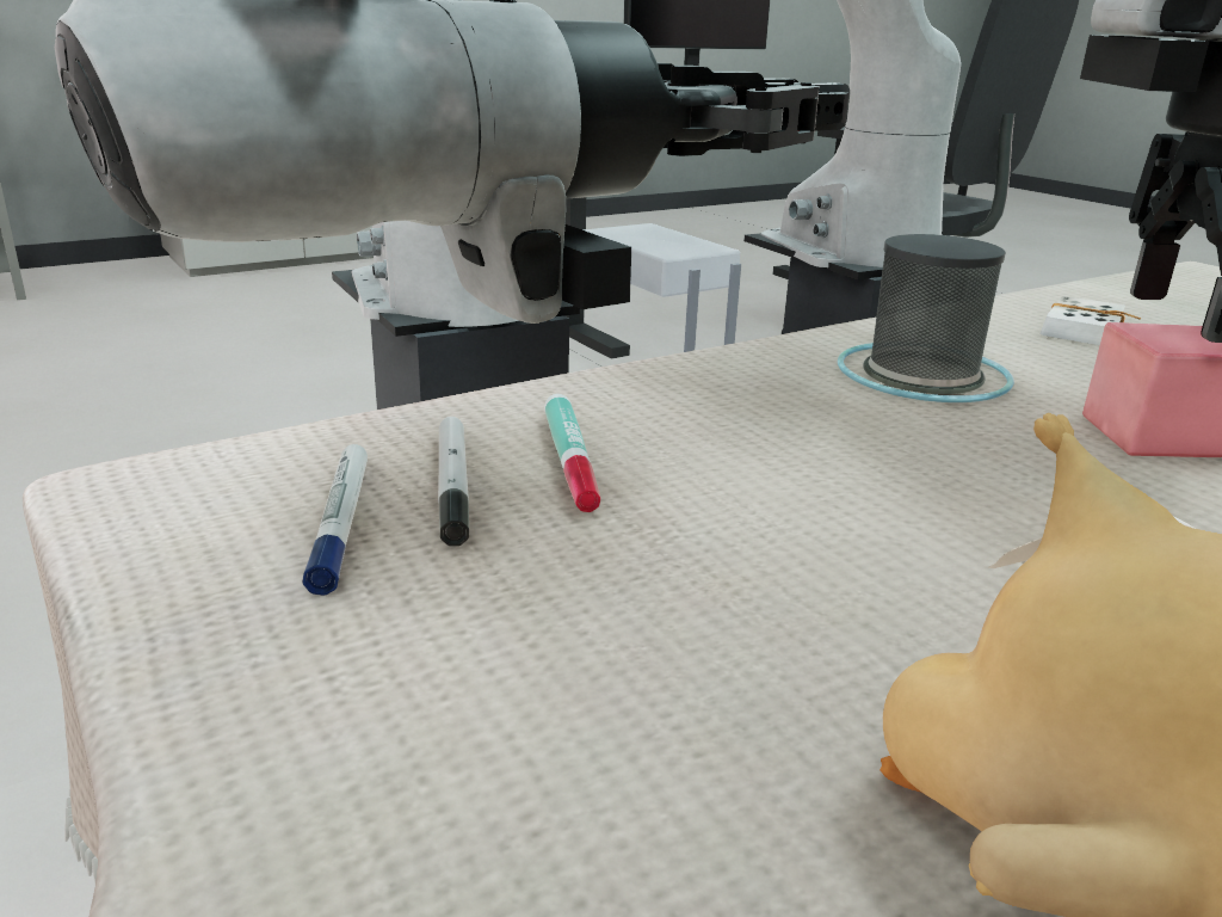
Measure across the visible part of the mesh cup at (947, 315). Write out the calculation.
Real span ≈ 7.9 cm
Edge pixels: (878, 304), (989, 322)
Span in pixels = √((989 − 878)² + (322 − 304)²) = 112 px
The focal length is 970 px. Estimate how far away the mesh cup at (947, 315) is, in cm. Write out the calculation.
Depth = focal length × real span / span in pixels = 970 × 7.9 / 112 = 68.4 cm
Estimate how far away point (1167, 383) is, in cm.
59.3
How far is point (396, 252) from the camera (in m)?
0.814
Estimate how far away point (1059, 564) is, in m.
0.293
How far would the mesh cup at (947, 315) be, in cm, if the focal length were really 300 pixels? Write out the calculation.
Depth = focal length × real span / span in pixels = 300 × 7.9 / 112 = 21.2 cm
